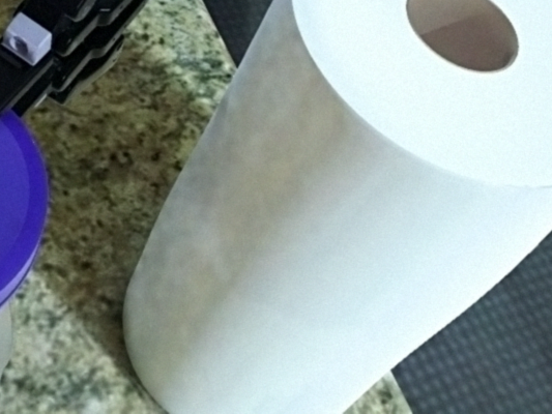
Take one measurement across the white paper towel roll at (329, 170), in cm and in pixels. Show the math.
Real size ≈ 13.5 cm
Edges: (215, 110), (512, 268)
Apparent size = √((512 - 215)² + (268 - 110)²) = 336 px
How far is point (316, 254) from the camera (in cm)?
35.1
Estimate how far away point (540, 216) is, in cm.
32.6
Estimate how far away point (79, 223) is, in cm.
56.6
